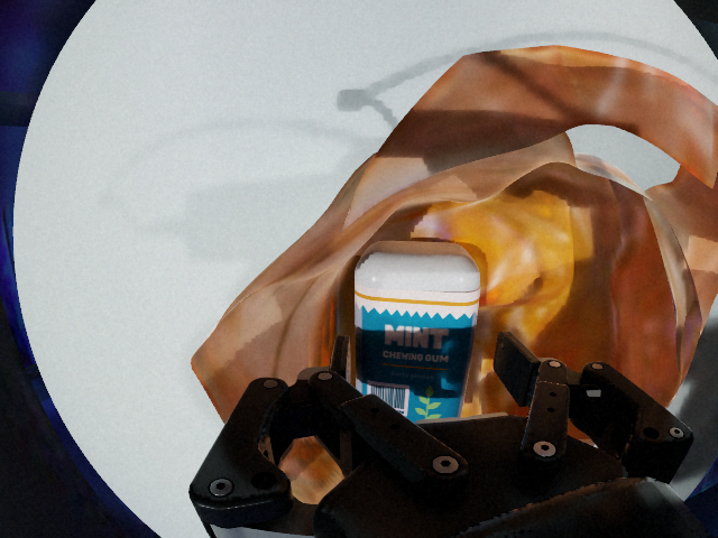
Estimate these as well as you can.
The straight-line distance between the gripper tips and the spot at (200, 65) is 23 centimeters.
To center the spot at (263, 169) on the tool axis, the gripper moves 9 centimeters left and 9 centimeters up.
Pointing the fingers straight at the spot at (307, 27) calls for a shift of 6 centimeters left and 18 centimeters up.
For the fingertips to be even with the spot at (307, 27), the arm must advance 4 centimeters.
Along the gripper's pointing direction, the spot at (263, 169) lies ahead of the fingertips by 4 centimeters.
